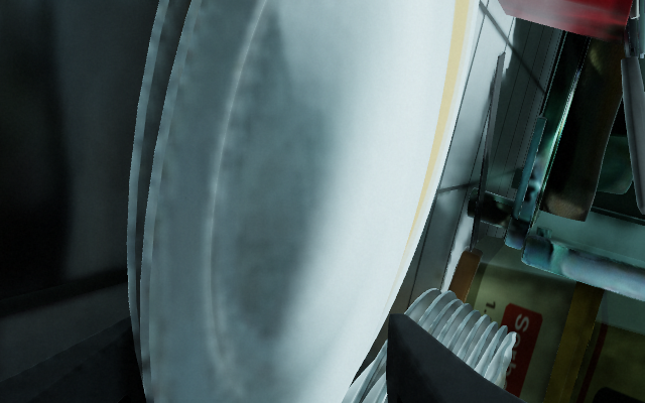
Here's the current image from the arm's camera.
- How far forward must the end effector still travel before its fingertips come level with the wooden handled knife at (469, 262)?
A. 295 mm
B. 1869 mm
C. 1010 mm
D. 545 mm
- A. 295 mm
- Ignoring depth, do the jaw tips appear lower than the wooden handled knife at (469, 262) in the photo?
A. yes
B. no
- A. yes
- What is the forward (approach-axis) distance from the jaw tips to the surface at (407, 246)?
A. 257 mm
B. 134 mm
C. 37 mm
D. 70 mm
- B. 134 mm
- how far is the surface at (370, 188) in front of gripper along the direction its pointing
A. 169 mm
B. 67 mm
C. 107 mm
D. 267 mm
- C. 107 mm
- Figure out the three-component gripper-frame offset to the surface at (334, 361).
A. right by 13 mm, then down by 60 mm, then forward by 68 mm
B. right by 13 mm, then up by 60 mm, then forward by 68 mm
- A. right by 13 mm, then down by 60 mm, then forward by 68 mm
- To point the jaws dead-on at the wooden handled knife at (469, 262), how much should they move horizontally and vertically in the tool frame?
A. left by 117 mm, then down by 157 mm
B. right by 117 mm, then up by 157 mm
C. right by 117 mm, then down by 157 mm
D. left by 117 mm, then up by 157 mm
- C. right by 117 mm, then down by 157 mm
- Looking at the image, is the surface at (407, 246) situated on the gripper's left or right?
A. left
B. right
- B. right
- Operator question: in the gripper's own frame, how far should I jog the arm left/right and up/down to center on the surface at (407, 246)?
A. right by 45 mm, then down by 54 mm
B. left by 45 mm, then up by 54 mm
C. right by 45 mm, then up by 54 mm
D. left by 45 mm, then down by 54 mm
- A. right by 45 mm, then down by 54 mm
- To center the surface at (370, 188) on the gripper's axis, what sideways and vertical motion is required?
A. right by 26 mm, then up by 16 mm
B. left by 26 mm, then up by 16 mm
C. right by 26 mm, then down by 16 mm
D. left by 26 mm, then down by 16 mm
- C. right by 26 mm, then down by 16 mm
